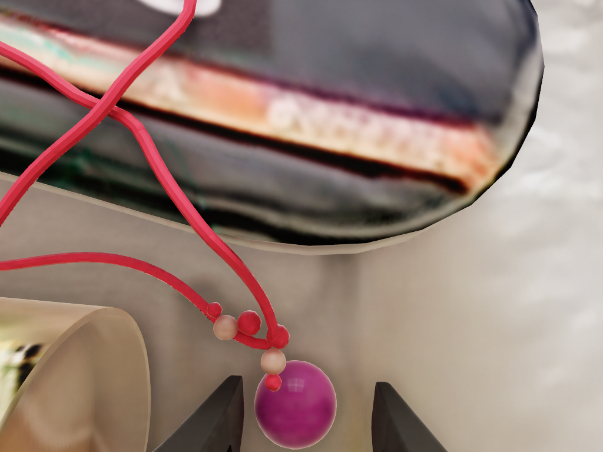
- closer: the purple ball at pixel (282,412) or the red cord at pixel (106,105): The red cord.
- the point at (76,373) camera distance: 4.1 in.
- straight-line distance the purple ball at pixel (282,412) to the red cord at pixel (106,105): 2.8 in.
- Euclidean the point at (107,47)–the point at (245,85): 0.9 in.
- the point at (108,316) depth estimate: 3.7 in.
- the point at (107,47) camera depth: 2.9 in.
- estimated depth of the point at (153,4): 3.0 in.
